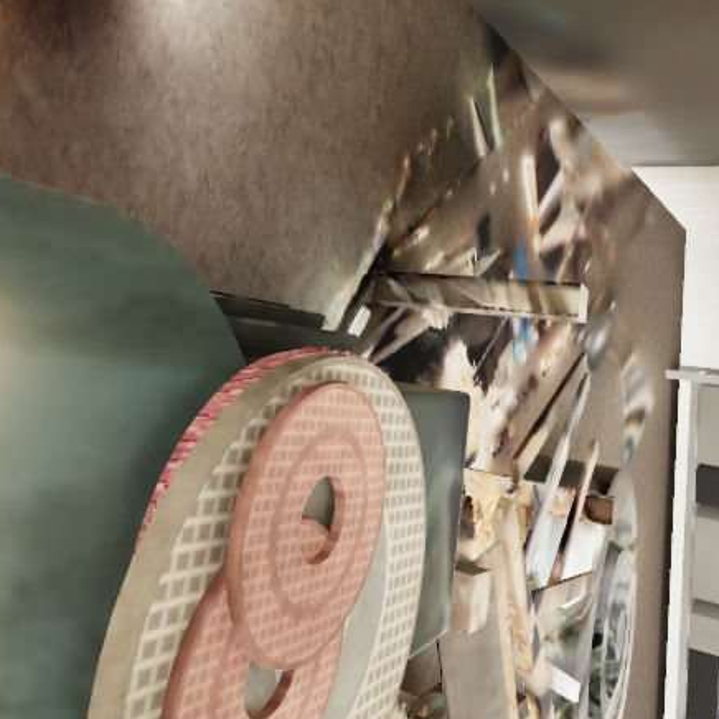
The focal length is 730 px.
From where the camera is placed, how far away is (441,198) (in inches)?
32.88

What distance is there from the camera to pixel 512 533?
0.466m

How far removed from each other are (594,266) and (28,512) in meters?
1.576

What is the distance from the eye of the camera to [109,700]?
11.0cm

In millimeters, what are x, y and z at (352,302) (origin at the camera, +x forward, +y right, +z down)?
(683, -7, -61)

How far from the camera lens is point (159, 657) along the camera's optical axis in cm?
11.5

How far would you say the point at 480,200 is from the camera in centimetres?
94.7

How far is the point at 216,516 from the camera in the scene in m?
0.122

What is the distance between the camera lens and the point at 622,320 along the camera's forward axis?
1924 mm

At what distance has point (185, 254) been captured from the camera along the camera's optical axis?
0.482m

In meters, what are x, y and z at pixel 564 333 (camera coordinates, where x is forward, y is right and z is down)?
(1.399, 0.390, -0.066)

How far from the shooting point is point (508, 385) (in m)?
1.123

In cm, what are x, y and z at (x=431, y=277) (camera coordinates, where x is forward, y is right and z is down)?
(68.5, 6.8, -8.5)
